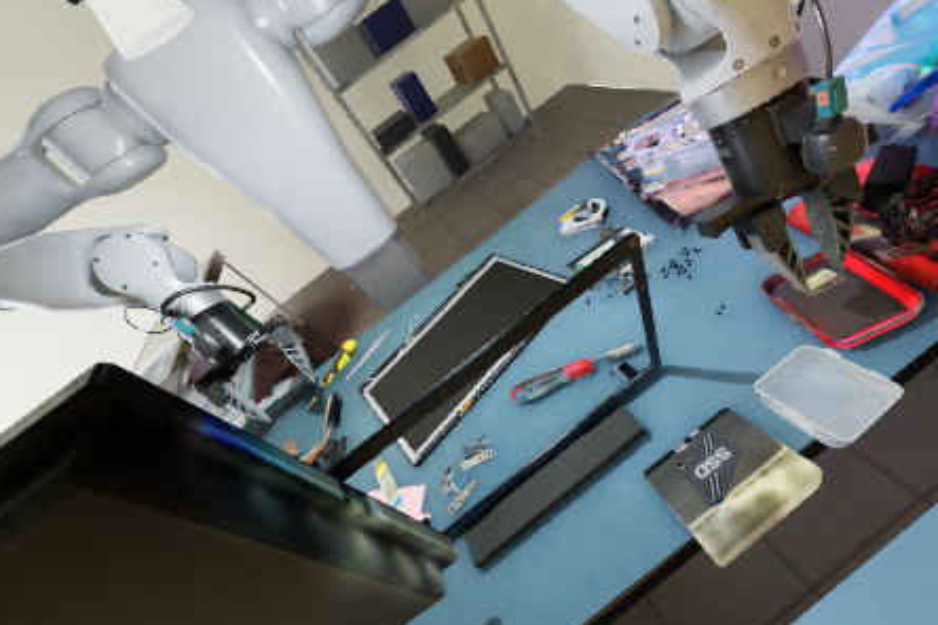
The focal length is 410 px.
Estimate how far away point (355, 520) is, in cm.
25.7
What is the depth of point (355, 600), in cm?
25.9
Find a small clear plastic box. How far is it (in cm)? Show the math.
Position in the image: (854, 400)
Opposite edges: (803, 430), (845, 361)
Span in the image = √((845 − 803)² + (430 − 361)²) = 81 px
True span ≈ 6.7 cm
Depth = focal length × true span / span in the image = 410 × 6.7 / 81 = 33.9 cm
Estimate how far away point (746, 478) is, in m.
0.311
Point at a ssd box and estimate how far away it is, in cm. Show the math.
Position in the image: (742, 503)
Opposite edges: (681, 521), (777, 441)
Span in the image = √((777 − 681)² + (521 − 441)²) = 125 px
True span ≈ 9.7 cm
Depth = focal length × true span / span in the image = 410 × 9.7 / 125 = 31.8 cm
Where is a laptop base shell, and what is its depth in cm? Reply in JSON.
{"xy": [679, 207], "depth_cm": 57.3}
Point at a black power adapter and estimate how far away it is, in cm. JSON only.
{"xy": [890, 163], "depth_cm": 39.4}
